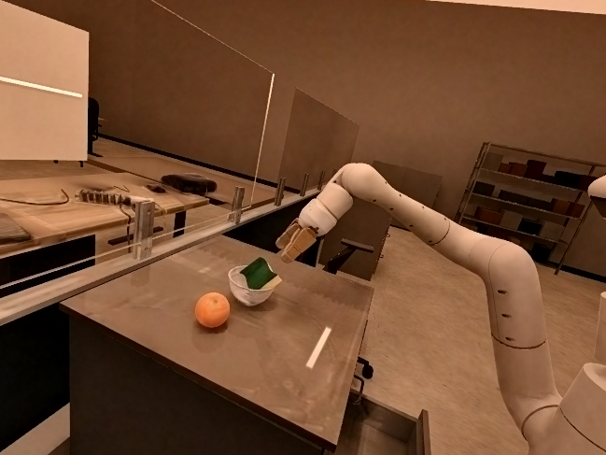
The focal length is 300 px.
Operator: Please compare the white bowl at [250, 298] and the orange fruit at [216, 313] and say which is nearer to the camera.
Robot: The orange fruit
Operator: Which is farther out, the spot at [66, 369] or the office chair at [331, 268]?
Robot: The office chair at [331, 268]
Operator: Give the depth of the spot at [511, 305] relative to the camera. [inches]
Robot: About 27.1 inches
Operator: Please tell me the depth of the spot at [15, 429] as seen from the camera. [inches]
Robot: About 29.6 inches
